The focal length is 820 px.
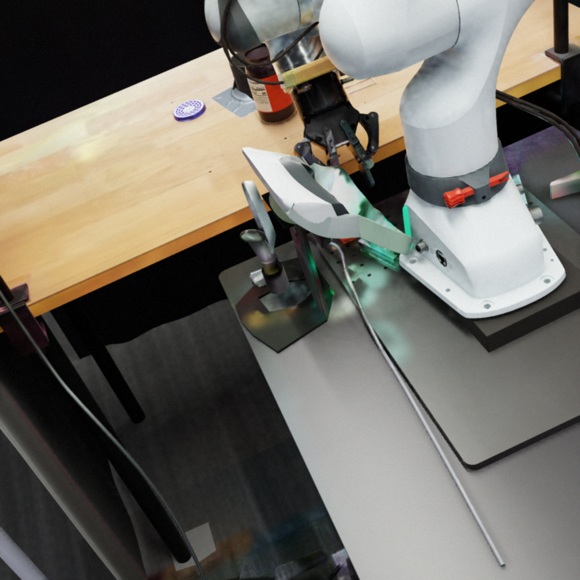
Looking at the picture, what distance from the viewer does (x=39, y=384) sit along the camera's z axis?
168.3cm

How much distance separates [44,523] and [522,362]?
4.910ft

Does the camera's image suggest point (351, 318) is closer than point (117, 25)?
Yes

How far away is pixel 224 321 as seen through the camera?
2.43 metres

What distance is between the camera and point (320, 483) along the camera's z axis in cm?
91.9

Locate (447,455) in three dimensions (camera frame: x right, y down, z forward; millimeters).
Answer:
(175, 183, 904)

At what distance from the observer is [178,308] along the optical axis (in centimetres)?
245.9

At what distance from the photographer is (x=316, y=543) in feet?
5.97

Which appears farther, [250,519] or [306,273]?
[250,519]

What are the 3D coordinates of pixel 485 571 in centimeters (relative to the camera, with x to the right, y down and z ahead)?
(19.2, 27.5, 79.7)

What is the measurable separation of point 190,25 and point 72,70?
0.30m

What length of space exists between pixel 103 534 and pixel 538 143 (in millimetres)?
1059

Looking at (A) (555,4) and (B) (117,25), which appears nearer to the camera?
(A) (555,4)

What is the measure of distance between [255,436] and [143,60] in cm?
97.4

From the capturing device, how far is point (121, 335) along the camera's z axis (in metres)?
2.45

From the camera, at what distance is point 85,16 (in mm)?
1876

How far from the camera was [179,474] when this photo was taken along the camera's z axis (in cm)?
205.6
